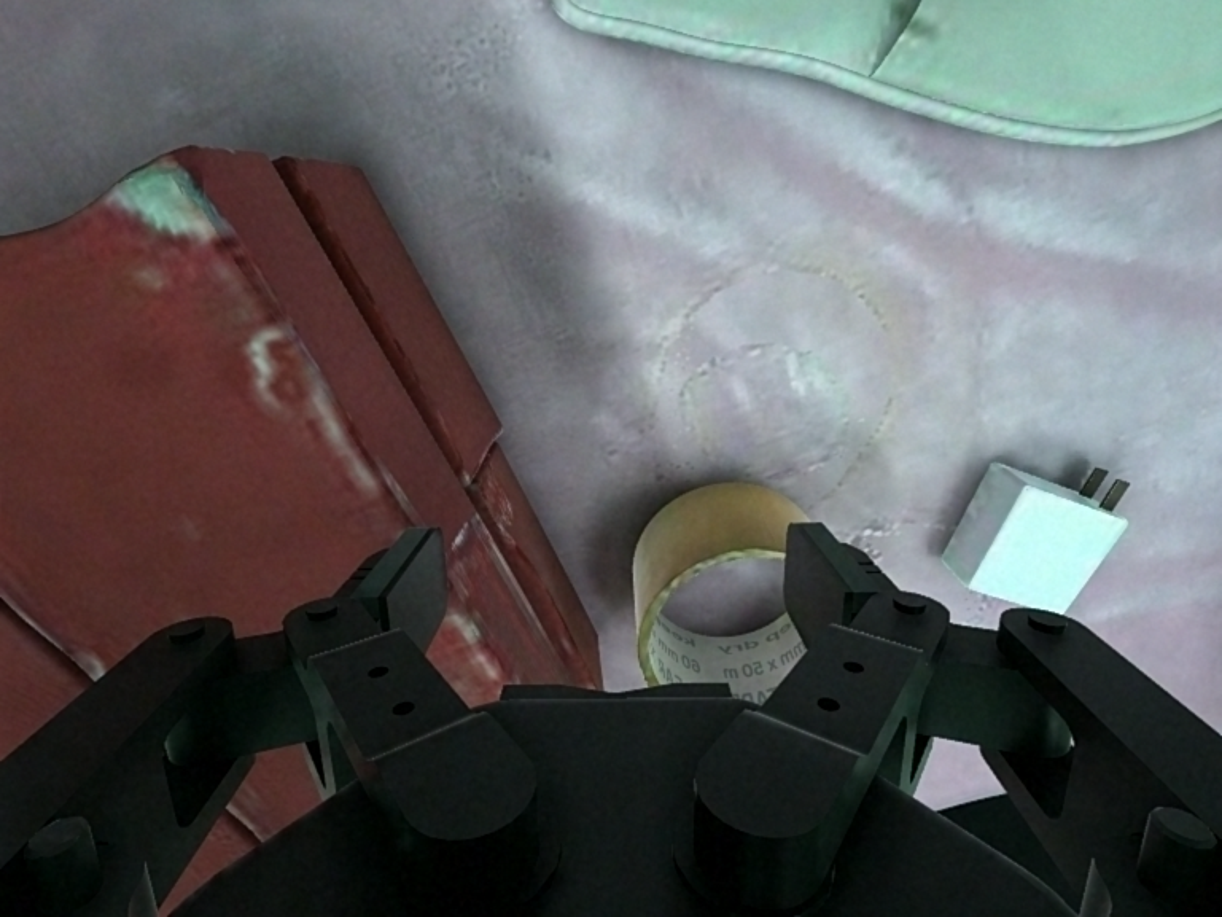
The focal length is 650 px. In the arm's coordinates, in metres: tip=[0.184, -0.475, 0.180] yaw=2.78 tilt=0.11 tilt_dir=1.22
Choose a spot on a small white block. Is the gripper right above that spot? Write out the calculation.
Small white block: at (1036, 537)
Spot straight below the gripper: (612, 399)
Offset right in the image: about 0.176 m
Offset up in the image: about -0.054 m
Image right, in the arm's axes = (cos(yaw), sin(yaw)) = (cos(2.78), sin(2.78)) = (-0.935, 0.354)
Image up, in the arm's axes = (-sin(yaw), cos(yaw)) = (-0.354, -0.935)
Move = offset right * image right + offset up * image up = 0.176 * (-0.935, 0.354) + (-0.054) * (-0.354, -0.935) = (-0.145, 0.113) m
Goal = tip + move = (0.184, -0.475) + (-0.145, 0.113) = (0.039, -0.362) m
Length of the move = sqrt((-0.145)^2 + 0.113^2) = 0.184 m
Lined up (within 0.02 m)? 0.184 >= 0.02, so no
